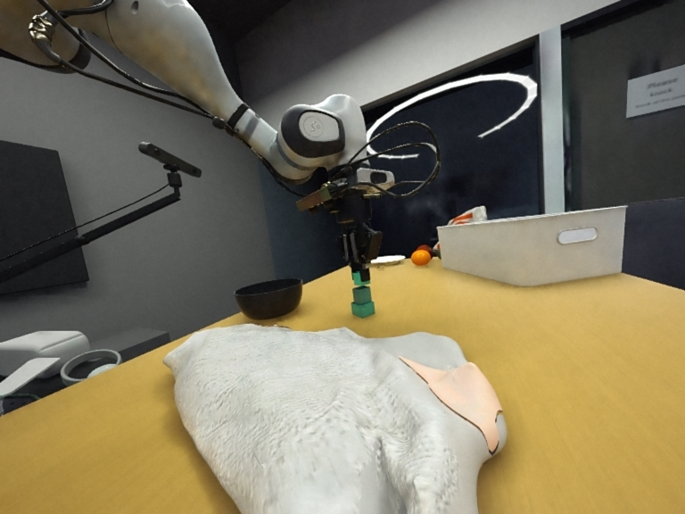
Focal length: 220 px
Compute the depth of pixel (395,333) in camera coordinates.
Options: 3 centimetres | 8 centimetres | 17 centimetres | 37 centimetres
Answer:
37 centimetres
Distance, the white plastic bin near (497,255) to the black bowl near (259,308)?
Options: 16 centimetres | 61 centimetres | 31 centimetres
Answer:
61 centimetres
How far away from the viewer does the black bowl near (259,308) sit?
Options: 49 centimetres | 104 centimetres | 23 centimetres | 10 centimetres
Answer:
49 centimetres
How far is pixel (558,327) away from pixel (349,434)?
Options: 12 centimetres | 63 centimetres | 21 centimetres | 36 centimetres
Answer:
36 centimetres
